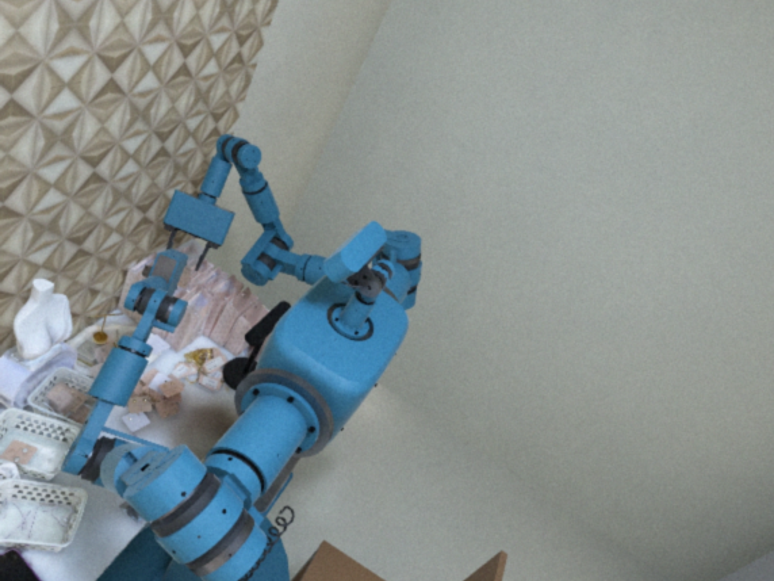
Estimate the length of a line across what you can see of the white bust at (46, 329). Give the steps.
True size ≈ 11.6 cm
Edges: (16, 314), (65, 339)
Size in the image = √((65 − 16)² + (339 − 314)²) = 55 px
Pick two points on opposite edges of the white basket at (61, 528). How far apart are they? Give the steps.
True size ≈ 12.4 cm
Edges: (37, 549), (44, 482)
Size in the image = √((44 − 37)² + (549 − 482)²) = 67 px
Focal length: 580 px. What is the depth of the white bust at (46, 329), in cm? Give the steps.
Distance from the camera = focal length × true size / size in the image = 580 × 11.6 / 55 = 122.3 cm
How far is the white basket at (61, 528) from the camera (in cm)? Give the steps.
Distance from the camera = focal length × true size / size in the image = 580 × 12.4 / 67 = 107.3 cm
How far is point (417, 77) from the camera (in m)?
2.172
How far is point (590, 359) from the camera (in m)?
2.529
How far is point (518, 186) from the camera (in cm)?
225.4
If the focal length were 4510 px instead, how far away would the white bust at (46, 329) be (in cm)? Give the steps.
Distance from the camera = focal length × true size / size in the image = 4510 × 11.6 / 55 = 951.2 cm
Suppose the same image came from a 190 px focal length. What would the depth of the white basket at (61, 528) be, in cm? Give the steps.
Distance from the camera = focal length × true size / size in the image = 190 × 12.4 / 67 = 35.2 cm
